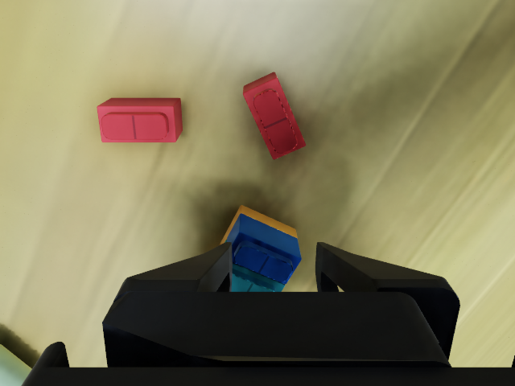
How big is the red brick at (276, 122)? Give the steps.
Real span ≈ 3.4 cm
Edges: (257, 79), (289, 152)
Span in the image = √((289 − 257)² + (152 − 79)²) = 80 px
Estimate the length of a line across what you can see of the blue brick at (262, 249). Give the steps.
Real span ≈ 3.6 cm
Edges: (228, 234), (298, 265)
Span in the image = √((298 − 228)² + (265 − 234)²) = 77 px
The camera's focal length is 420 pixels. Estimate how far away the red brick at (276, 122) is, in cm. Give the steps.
Depth = focal length × real span / span in the image = 420 × 3.4 / 80 = 17.9 cm
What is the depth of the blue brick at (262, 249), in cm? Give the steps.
Depth = focal length × real span / span in the image = 420 × 3.6 / 77 = 19.6 cm
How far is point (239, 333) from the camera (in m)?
0.09
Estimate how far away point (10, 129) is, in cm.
19.5
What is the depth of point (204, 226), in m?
0.22
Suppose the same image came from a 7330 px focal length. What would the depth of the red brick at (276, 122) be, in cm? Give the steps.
Depth = focal length × real span / span in the image = 7330 × 3.4 / 80 = 311.5 cm
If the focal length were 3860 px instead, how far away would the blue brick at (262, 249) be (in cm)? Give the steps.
Depth = focal length × real span / span in the image = 3860 × 3.6 / 77 = 180.5 cm
